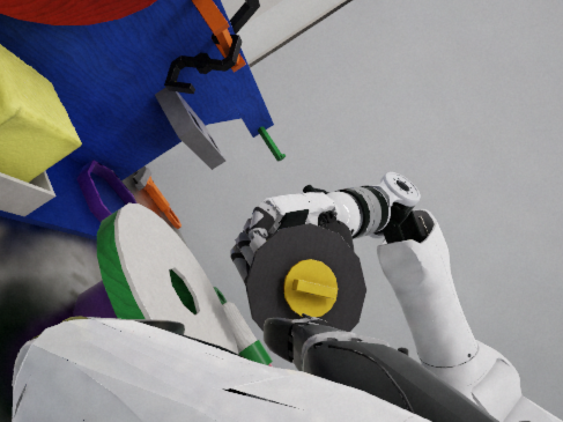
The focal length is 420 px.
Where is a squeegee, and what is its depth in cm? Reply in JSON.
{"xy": [146, 184], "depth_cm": 54.8}
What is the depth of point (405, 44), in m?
1.053
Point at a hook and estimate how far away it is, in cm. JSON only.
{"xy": [202, 59], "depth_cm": 31.6}
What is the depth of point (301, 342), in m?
0.130
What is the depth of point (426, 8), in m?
1.064
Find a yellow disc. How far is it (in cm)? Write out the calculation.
Position in the image: (316, 296)
Opposite edges: (283, 287), (337, 287)
Size in the image = 337 - 283 = 54 px
Real size ≈ 3.9 cm
Depth = focal length · real size / size in the image = 420 · 3.9 / 54 = 30.3 cm
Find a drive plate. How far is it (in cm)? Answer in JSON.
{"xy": [347, 267], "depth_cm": 32.0}
